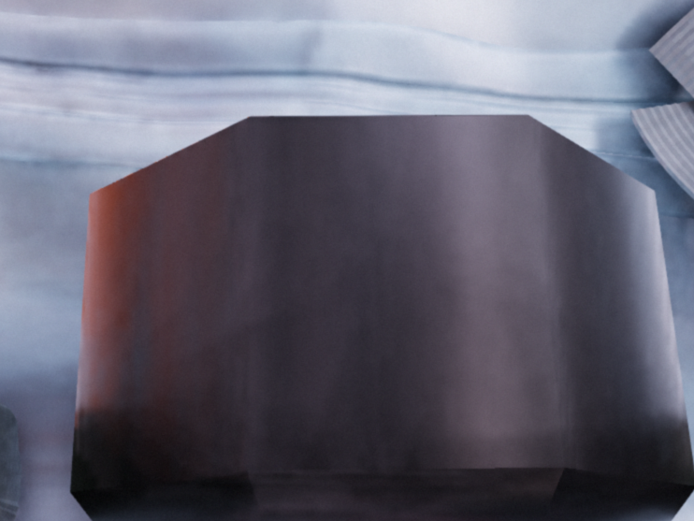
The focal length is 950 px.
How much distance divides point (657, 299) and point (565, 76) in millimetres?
85

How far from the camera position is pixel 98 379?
0.316 feet

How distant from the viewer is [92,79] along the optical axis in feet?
0.572

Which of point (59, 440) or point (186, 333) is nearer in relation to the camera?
point (186, 333)

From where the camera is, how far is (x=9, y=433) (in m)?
0.108

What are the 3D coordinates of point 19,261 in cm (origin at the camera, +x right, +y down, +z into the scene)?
(-5.9, 0.0, 16.7)

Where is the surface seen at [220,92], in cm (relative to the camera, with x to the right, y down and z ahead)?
(-2.3, -3.1, 17.4)

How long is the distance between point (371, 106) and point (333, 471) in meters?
0.105

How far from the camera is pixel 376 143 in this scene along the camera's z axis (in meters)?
0.089

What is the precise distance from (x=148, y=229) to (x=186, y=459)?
0.98 inches

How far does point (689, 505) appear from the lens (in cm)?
13.4

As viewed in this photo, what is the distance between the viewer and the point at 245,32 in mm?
175

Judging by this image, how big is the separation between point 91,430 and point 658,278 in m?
0.062

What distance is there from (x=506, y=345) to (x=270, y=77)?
0.104m

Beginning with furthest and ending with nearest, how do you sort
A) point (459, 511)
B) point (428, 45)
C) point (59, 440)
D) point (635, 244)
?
point (428, 45) → point (59, 440) → point (635, 244) → point (459, 511)

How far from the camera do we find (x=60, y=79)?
17.4 centimetres

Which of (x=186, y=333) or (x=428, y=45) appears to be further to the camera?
(x=428, y=45)

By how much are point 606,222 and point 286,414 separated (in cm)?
4.0

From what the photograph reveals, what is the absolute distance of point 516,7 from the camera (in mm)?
179

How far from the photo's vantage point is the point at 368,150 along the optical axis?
0.089 meters

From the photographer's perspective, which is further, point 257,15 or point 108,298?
point 257,15

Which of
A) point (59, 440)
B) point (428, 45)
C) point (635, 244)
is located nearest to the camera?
point (635, 244)

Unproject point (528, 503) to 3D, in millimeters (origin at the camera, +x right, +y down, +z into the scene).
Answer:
(15, 21, 82)
